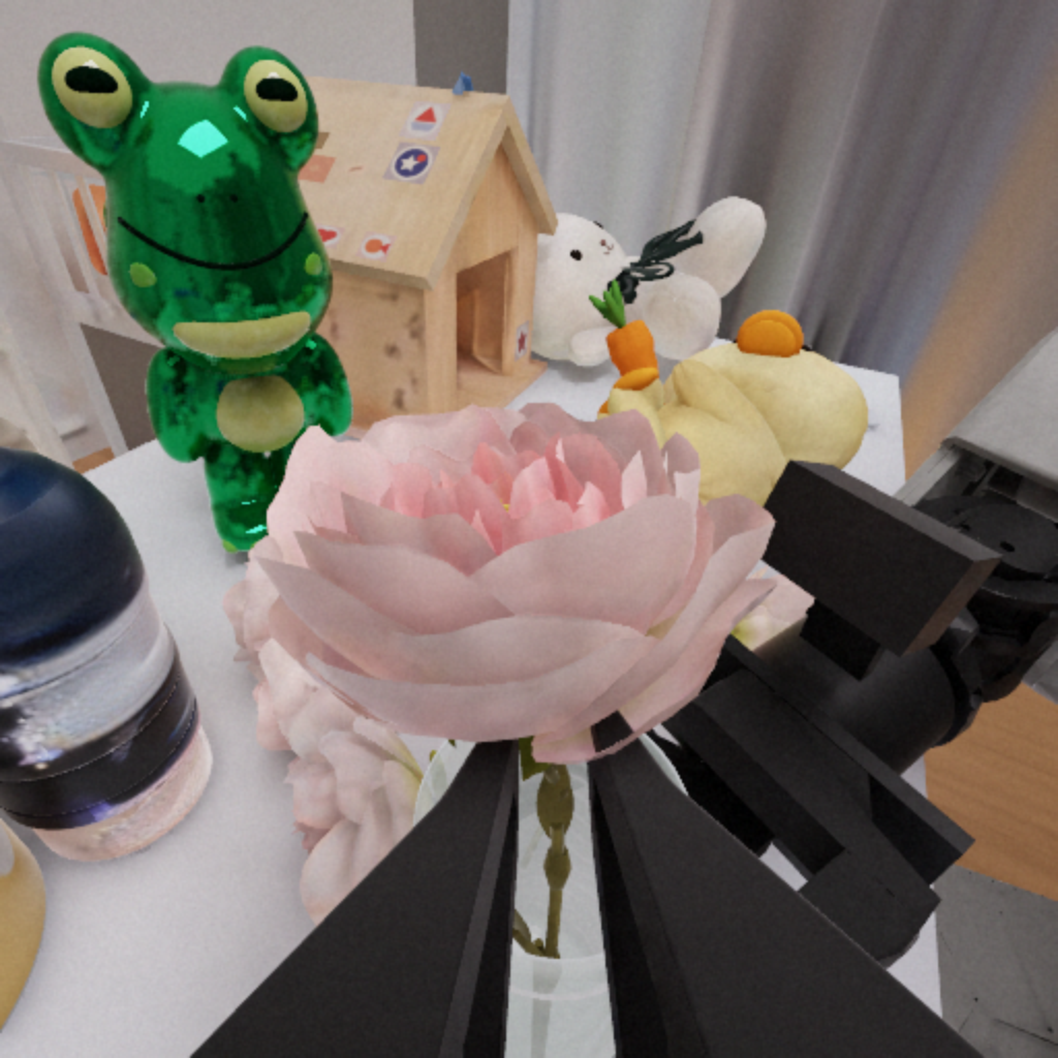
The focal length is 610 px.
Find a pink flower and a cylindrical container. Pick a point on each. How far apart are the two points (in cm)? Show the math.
Pink flower: at (558, 556), depth ≈ 7.8 cm
Cylindrical container: at (91, 742), depth ≈ 21.2 cm
Gap across the image ≈ 17.1 cm
Depth gap = 21.2 - 7.8 = 13.4 cm
Distance = √(gap across the image² + depth gap²) = √(17.1² + 13.4²) = 21.7 cm
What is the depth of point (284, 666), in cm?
25.4
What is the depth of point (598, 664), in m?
0.077
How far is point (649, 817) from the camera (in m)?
0.069
